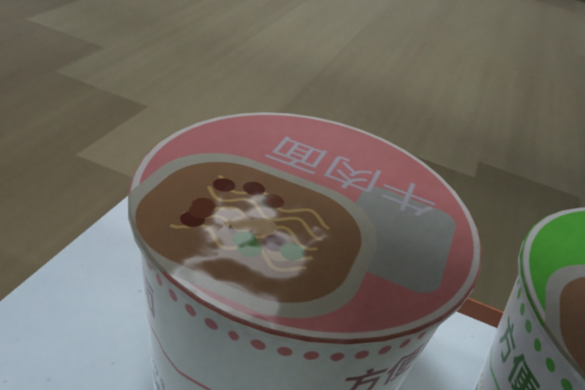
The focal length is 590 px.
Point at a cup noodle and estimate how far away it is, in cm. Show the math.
Position in the image: (272, 250)
Edge pixels: (143, 280), (476, 280)
Size in the image = 476 - 143 = 333 px
Physical size ≈ 11.0 cm
Depth = focal length · physical size / size in the image = 590 · 11.0 / 333 = 19.5 cm
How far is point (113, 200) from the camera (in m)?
0.530
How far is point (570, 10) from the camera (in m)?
1.439
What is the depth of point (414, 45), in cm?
101.4
